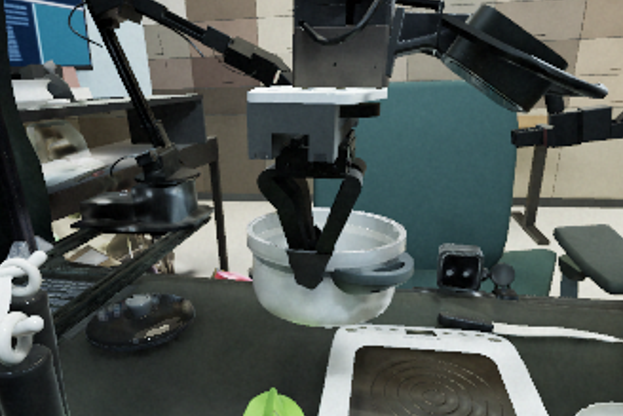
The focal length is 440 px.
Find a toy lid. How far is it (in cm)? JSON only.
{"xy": [160, 314], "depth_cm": 47.3}
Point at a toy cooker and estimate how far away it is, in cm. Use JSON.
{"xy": [384, 386], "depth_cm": 32.6}
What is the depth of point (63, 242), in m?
0.705
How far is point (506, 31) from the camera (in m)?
0.186
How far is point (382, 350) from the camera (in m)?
0.369
